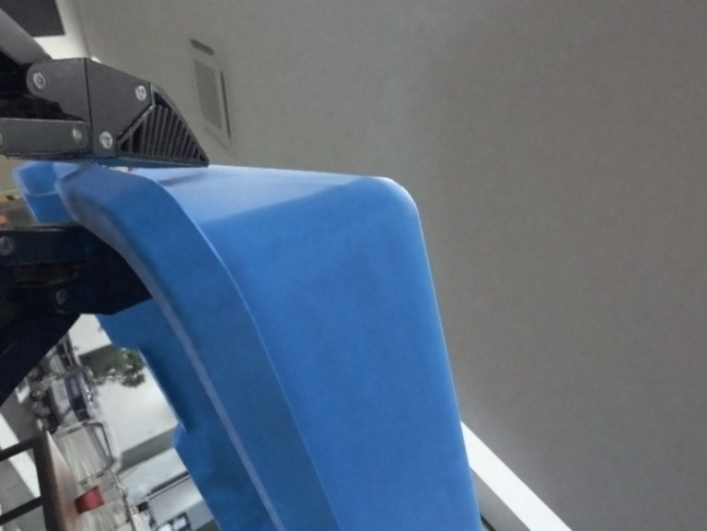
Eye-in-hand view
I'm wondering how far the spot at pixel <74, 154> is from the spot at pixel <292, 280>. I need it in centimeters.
6.9 centimeters
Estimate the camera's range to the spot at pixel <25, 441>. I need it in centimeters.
164.3 centimeters
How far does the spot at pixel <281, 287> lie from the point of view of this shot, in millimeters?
98 millimeters
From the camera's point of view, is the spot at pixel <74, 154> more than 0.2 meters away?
no
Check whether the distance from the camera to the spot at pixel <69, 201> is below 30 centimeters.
yes
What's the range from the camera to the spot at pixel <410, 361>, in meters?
0.136 meters
